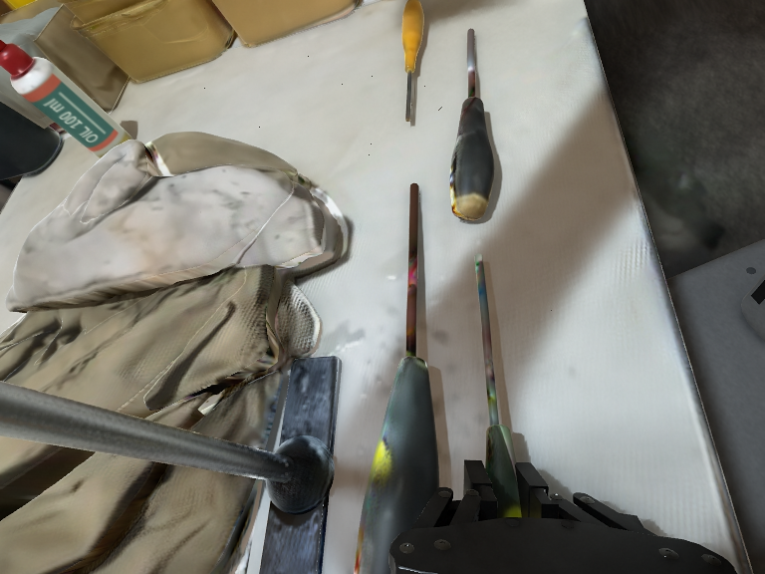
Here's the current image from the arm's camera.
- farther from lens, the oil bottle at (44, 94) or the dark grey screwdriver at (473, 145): The oil bottle
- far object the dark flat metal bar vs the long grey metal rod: The dark flat metal bar
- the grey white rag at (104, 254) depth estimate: 25.4 centimeters
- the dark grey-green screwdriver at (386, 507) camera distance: 17.7 centimeters
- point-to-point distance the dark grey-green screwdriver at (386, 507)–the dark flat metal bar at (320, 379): 8.7 centimeters
